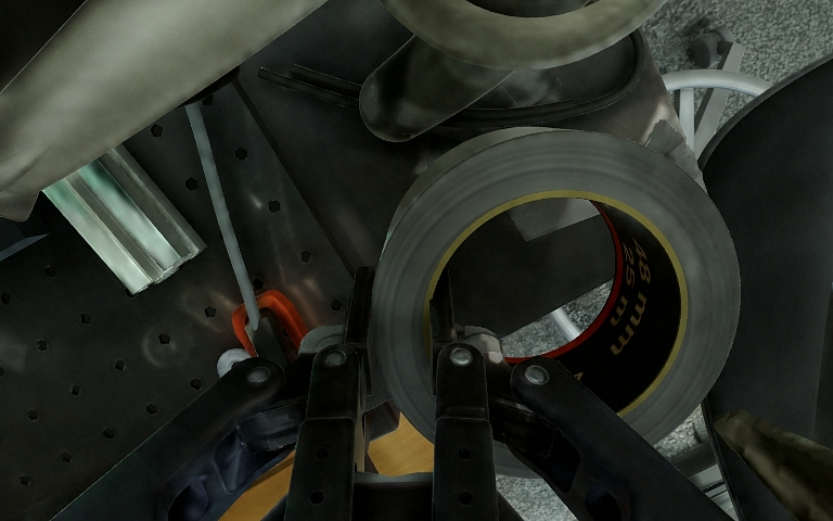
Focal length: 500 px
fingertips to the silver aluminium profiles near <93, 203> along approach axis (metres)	0.040
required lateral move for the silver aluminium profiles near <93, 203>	left
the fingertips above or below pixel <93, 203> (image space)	below
